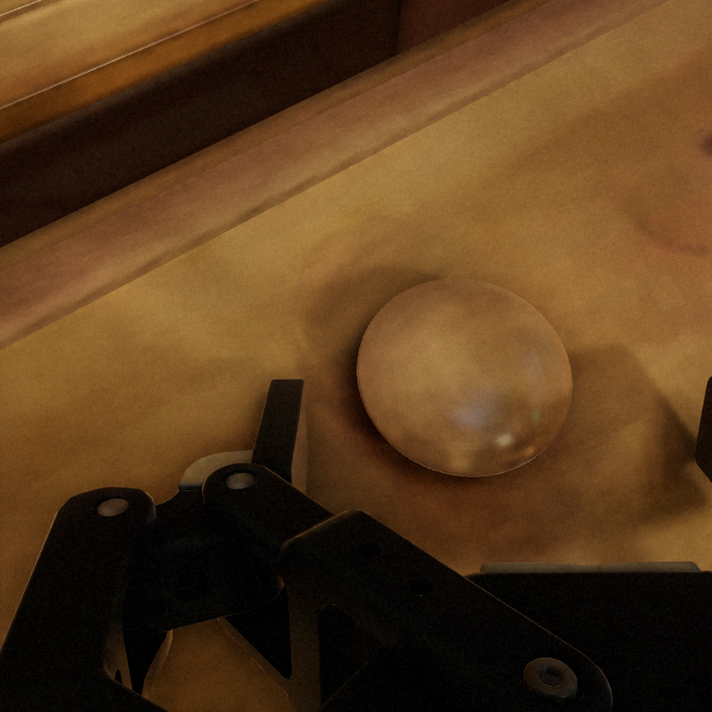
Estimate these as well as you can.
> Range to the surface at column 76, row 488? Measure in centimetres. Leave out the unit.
15.8
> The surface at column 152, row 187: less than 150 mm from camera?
no
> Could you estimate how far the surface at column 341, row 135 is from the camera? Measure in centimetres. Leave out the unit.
20.9
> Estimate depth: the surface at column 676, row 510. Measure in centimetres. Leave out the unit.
16.2
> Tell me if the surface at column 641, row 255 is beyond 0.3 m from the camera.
no
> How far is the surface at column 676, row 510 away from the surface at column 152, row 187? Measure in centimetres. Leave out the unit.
18.1
